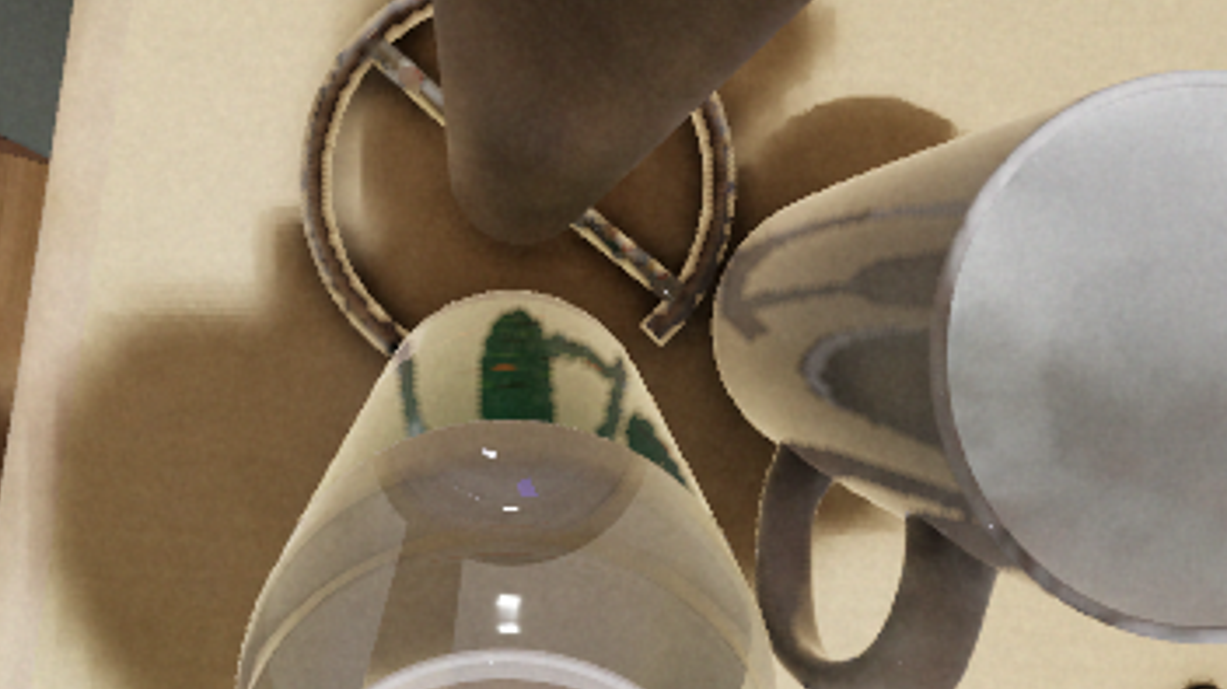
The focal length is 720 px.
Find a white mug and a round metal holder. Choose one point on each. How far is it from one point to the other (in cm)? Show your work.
White mug: at (1207, 281), depth ≈ 14.9 cm
Round metal holder: at (414, 78), depth ≈ 21.6 cm
Gap in the image plane ≈ 18.5 cm
Depth gap = 21.6 - 14.9 = 6.7 cm
Distance = √(gap in the image plane² + depth gap²) = √(18.5² + 6.7²) = 19.7 cm
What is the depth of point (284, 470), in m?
0.23
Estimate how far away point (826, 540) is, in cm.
23.3
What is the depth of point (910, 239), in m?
0.12
